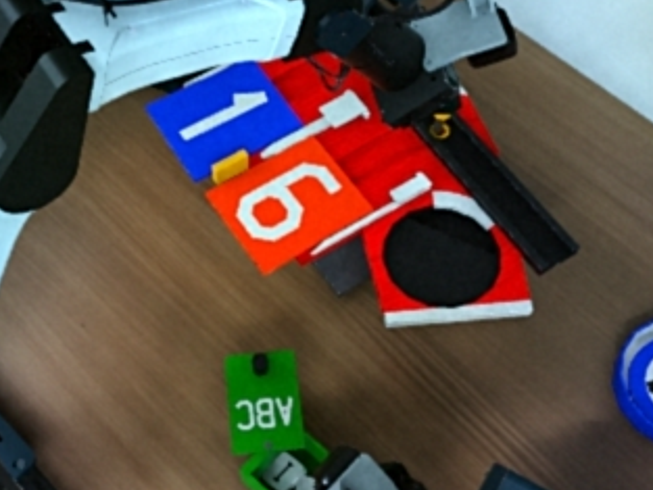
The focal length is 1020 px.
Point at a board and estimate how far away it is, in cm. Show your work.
Position in the image: (449, 192)
Endpoints: (275, 88), (529, 300)
Size in the image = sqrt((529 - 275)**2 + (300 - 88)**2) = 331 px
Real size ~ 33.1 cm
Depth = focal length * real size / size in the image = 1020 * 33.1 / 331 = 102.0 cm
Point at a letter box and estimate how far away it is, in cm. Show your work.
Position in the image: (268, 430)
Endpoints: (231, 449), (302, 425)
Size in the image = sqrt((302 - 231)**2 + (449 - 425)**2) = 75 px
Real size ~ 6.8 cm
Depth = focal length * real size / size in the image = 1020 * 6.8 / 75 = 92.5 cm
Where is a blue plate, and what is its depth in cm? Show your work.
Position in the image: (220, 119)
Endpoints: (169, 145), (277, 91)
Size in the image = sqrt((277 - 169)**2 + (145 - 91)**2) = 121 px
Real size ~ 12.5 cm
Depth = focal length * real size / size in the image = 1020 * 12.5 / 121 = 105.4 cm
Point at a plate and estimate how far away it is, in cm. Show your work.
Position in the image: (316, 190)
Endpoints: (233, 235), (343, 171)
Size in the image = sqrt((343 - 233)**2 + (235 - 171)**2) = 127 px
Real size ~ 12.6 cm
Depth = focal length * real size / size in the image = 1020 * 12.6 / 127 = 101.2 cm
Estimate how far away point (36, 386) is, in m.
1.028
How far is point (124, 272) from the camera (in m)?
1.083
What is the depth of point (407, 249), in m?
0.952
